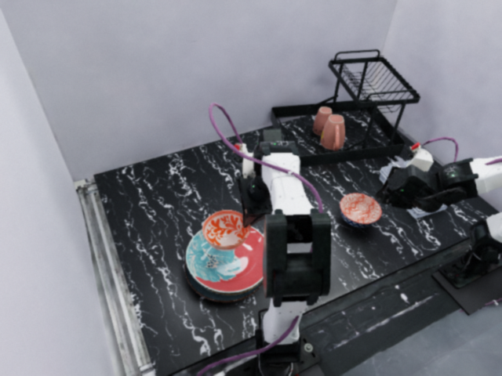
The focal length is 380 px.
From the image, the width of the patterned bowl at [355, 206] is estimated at 11.4 centimeters.
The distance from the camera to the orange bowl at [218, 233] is 93.5 centimeters.
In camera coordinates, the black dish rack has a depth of 124.2 centimeters.
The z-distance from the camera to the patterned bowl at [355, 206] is 114.4 centimeters.
